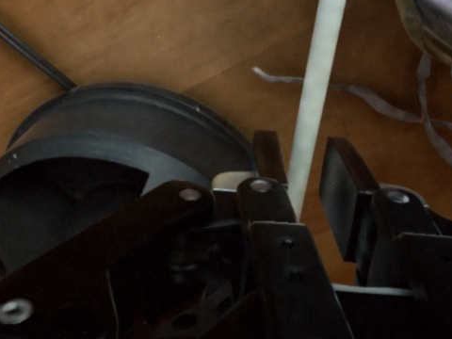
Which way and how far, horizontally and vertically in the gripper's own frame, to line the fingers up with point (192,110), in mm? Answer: It's 37 mm left and 19 mm down in the gripper's frame.
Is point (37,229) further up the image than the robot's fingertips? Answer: No.
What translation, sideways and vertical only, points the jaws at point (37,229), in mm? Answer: Translate 115 mm left and 75 mm down.
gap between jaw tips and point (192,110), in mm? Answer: That's about 110 mm.
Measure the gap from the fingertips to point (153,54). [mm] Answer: roughly 127 mm
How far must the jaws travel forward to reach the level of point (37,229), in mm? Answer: About 81 mm, forward only.
